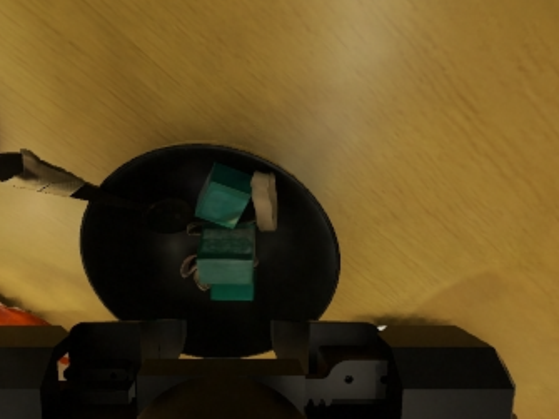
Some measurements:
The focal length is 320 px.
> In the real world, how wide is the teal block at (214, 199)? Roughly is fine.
0.03 meters
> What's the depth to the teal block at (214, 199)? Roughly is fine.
0.23 meters
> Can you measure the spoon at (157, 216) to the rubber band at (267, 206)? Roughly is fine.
0.08 meters
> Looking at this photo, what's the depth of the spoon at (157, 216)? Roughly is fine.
0.25 meters
